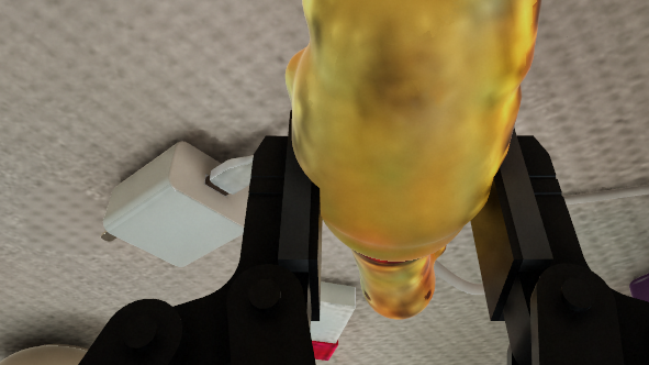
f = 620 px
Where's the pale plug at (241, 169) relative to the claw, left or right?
left
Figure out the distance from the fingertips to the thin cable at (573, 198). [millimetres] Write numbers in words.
two hundred seven millimetres
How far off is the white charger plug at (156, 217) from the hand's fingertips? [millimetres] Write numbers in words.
one hundred seventy-nine millimetres
